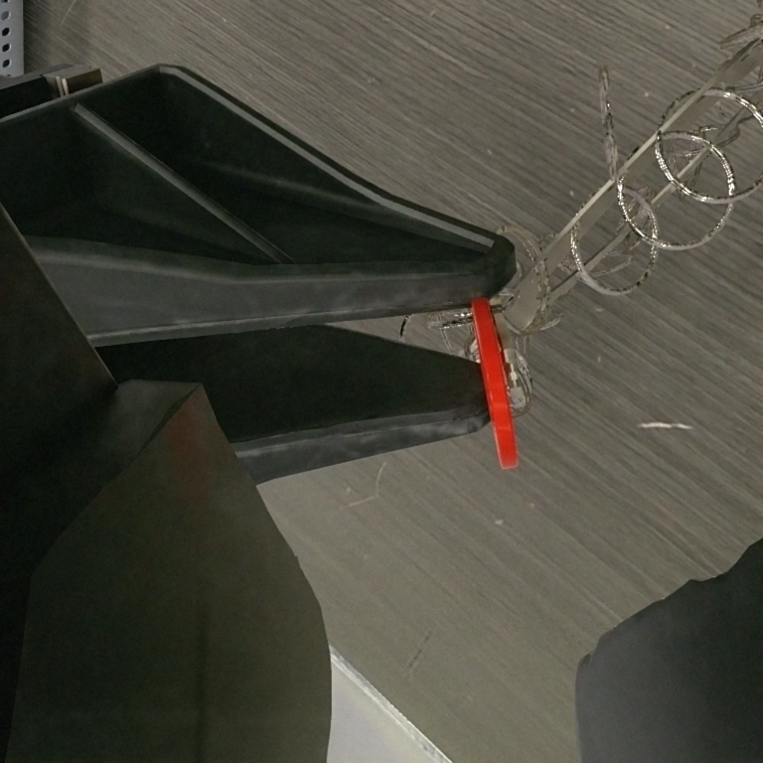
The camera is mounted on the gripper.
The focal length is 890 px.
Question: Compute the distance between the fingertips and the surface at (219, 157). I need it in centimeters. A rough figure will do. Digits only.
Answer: 12

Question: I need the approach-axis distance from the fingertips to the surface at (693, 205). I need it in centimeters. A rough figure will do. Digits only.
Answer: 30

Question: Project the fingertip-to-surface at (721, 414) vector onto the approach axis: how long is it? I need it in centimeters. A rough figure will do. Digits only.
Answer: 30

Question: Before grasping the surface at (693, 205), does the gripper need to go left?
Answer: No

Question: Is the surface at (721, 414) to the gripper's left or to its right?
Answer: right

